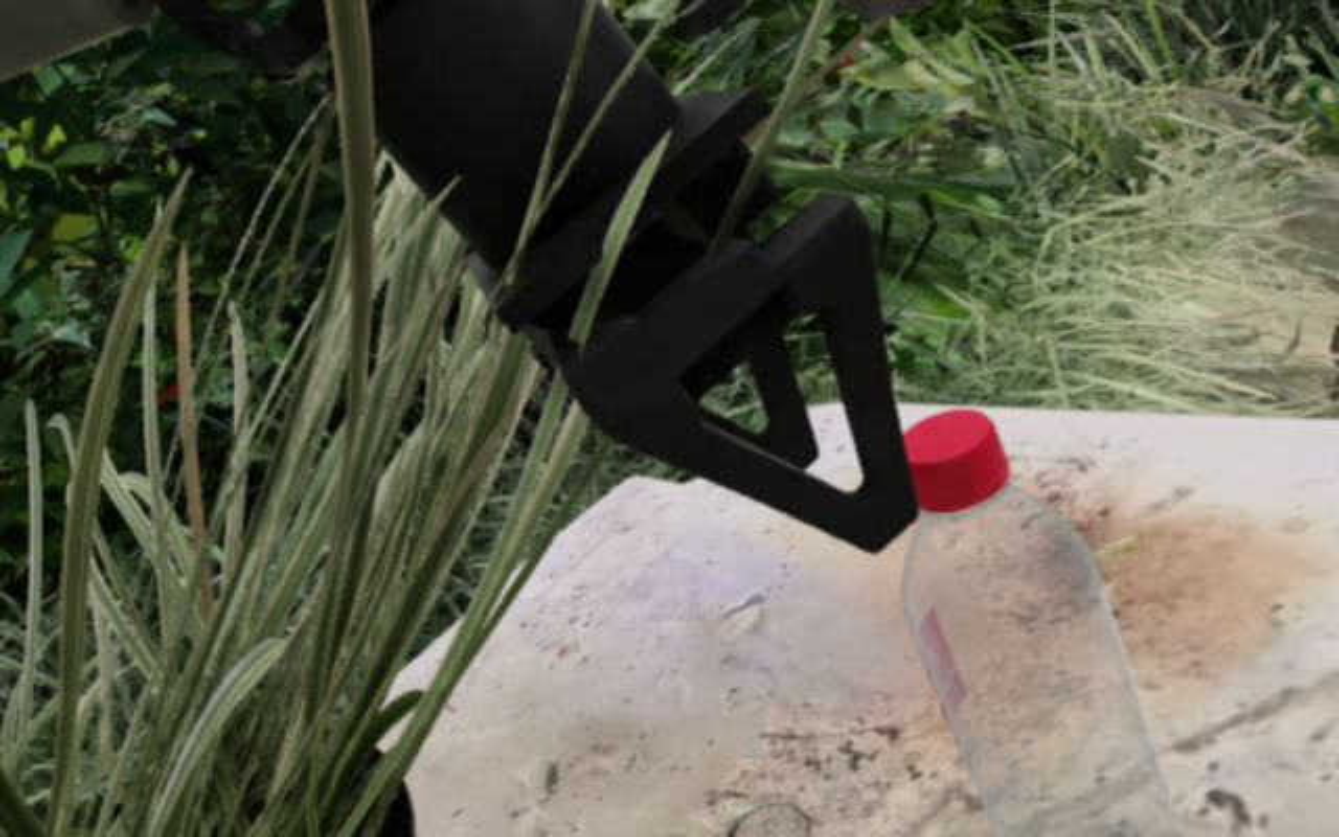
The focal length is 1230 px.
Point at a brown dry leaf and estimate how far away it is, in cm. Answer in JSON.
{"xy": [185, 379], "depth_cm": 46.1}
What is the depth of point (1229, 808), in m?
0.46
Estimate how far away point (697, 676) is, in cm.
65.9
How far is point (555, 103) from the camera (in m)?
0.25
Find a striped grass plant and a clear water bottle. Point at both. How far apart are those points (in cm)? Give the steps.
Striped grass plant: at (348, 766), depth ~ 36.6 cm
Clear water bottle: at (1022, 674), depth ~ 37.6 cm
Gap in the image plane ~ 20.5 cm
Depth gap = 37.6 - 36.6 = 1.0 cm
Straight-line distance = sqrt(gap in the image plane**2 + depth gap**2) = sqrt(20.5**2 + 1.0**2) = 20.5 cm
